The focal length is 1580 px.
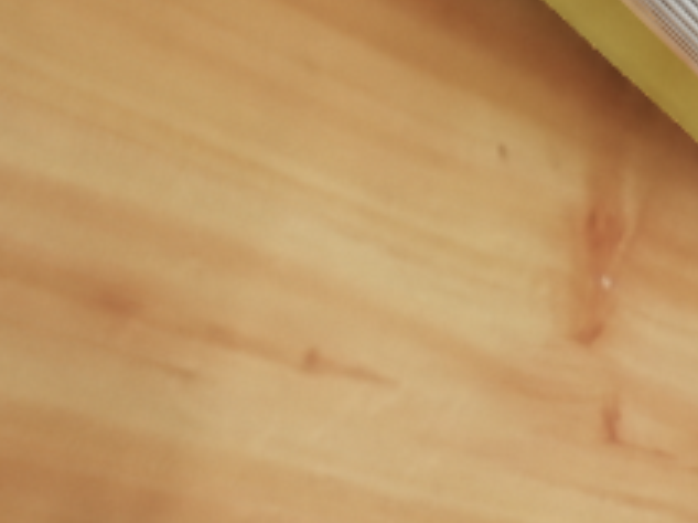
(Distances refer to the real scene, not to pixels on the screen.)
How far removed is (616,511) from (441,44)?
0.10 m

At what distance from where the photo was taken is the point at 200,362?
227 mm

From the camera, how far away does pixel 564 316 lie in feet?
0.92

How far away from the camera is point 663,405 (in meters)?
0.30

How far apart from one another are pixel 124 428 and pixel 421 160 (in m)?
0.07

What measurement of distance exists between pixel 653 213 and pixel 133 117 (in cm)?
11.8

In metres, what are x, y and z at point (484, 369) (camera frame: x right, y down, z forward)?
(0.023, 0.018, 0.268)

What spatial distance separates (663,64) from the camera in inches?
9.42

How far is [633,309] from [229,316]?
3.74 inches

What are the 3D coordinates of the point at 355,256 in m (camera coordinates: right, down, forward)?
(0.001, -0.001, 0.245)

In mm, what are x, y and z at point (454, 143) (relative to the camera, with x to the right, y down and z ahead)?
(17, -19, 256)

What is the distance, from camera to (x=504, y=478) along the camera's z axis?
275mm

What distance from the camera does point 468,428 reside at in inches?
10.52

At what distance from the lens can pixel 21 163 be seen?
203 mm

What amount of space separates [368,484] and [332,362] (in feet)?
0.07

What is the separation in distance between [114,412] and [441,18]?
0.270 ft

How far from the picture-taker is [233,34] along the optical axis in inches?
8.79

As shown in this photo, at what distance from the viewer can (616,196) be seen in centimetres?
28.6
